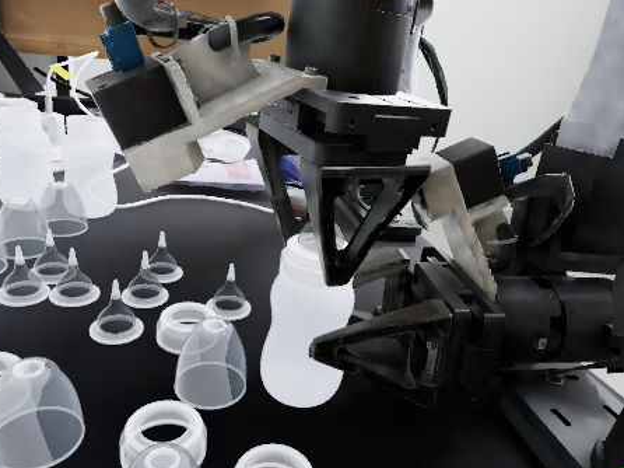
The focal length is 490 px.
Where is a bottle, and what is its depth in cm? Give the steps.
Pixel: (86, 147)
Edges: (85, 115), (92, 218)
Size in pixels = sqrt((92 - 85)^2 + (218 - 115)^2) = 103 px
Physical size ≈ 10.7 cm
Distance from the camera = focal length * physical size / size in pixels = 490 * 10.7 / 103 = 50.9 cm
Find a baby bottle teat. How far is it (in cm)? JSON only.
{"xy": [158, 261], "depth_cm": 42.4}
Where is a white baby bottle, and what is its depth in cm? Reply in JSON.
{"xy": [291, 348], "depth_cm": 28.7}
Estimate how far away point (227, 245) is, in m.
0.511
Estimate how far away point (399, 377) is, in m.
0.290
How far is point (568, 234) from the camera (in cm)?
29.4
